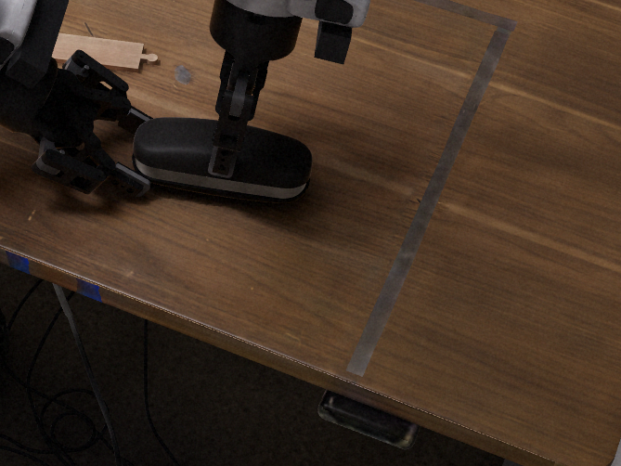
Prompt: Which of these is closer to the viewer: the point at (472, 443) or the point at (265, 429)?
Response: point at (472, 443)

Prompt: Can you tell me which is farther away, the point at (589, 412) or the point at (598, 171)?
Response: point at (598, 171)

Prompt: From the camera, how far is the point at (496, 356)? Use centimeters. Leave out the unit.
Response: 117

Prompt: So how far away from us is the point at (45, 331) in this picture? Use centimeters. Leave out the unit.
Response: 218

